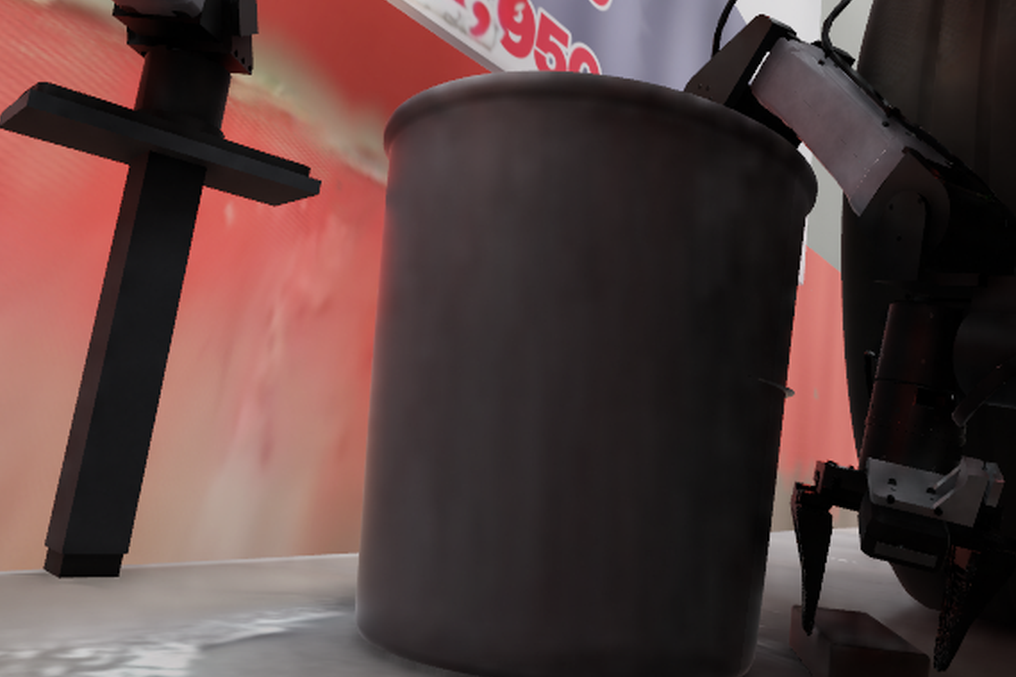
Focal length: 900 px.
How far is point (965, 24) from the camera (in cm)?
69.4
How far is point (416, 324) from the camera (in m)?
0.493
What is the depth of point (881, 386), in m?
0.544
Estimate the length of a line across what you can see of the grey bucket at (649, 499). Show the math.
True size ~ 25.1 cm
Edges: (371, 367), (794, 393)
Size in the image = sqrt((794 - 371)**2 + (393 - 367)**2) = 424 px
